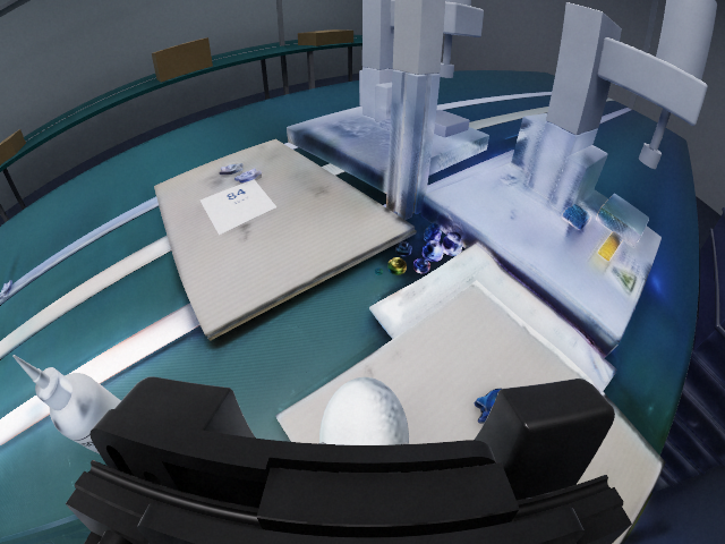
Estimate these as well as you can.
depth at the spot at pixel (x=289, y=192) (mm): 472
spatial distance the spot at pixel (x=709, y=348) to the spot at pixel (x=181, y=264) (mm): 1032
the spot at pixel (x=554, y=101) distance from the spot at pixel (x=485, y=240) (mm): 231
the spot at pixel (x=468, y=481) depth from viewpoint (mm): 31
